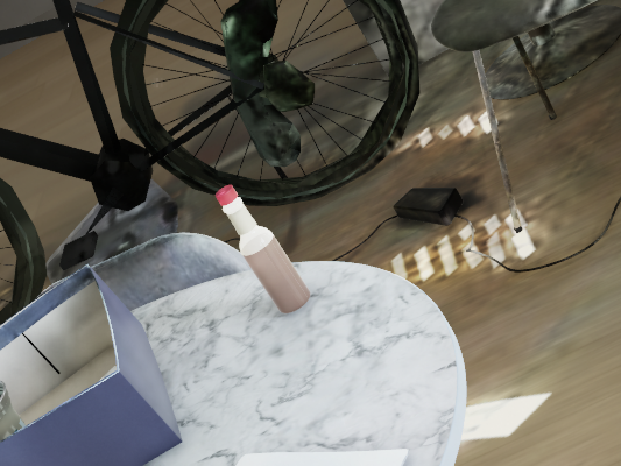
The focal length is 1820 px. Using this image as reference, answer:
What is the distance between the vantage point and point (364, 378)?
6.491 feet

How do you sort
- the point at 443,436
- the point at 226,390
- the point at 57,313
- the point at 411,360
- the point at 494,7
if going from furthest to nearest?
the point at 494,7
the point at 57,313
the point at 226,390
the point at 411,360
the point at 443,436

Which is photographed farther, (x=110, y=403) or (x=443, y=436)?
(x=110, y=403)

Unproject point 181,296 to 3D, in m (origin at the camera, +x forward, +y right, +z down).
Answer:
(2.426, -0.173, 0.085)

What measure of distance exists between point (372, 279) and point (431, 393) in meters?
0.315

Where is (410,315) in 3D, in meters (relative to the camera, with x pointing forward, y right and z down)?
(2.041, 0.113, 0.092)

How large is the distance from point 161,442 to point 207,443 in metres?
0.062

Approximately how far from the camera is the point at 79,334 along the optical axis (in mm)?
2336

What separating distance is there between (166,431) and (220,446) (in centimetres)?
8.1

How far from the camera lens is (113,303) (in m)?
2.244

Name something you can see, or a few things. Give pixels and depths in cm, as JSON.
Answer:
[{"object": "chair", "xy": [486, 22], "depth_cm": 353.9}, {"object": "sauce bottle", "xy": [273, 258], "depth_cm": 217.2}]

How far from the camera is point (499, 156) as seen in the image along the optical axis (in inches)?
146.83

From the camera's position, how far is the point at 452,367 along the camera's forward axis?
6.224 feet

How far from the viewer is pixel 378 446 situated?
1845 mm

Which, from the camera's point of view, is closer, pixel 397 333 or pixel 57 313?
pixel 397 333

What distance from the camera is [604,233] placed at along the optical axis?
3.573 meters

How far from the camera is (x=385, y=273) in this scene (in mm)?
2162

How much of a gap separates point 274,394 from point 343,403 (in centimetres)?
12.6
